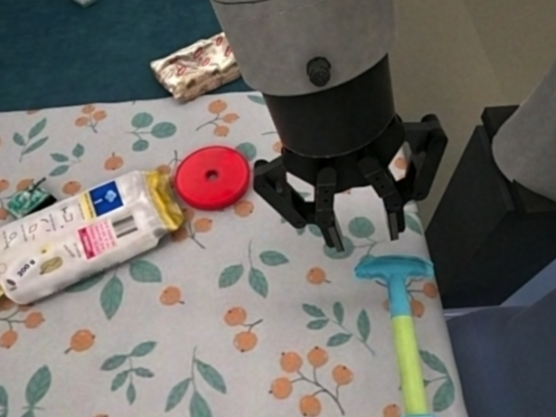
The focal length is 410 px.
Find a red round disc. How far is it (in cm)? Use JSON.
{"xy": [202, 164], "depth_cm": 52.9}
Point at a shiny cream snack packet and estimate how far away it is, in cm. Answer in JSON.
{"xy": [193, 73], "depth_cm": 59.1}
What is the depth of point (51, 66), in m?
0.660
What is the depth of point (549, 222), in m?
0.528
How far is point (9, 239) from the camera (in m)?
0.462
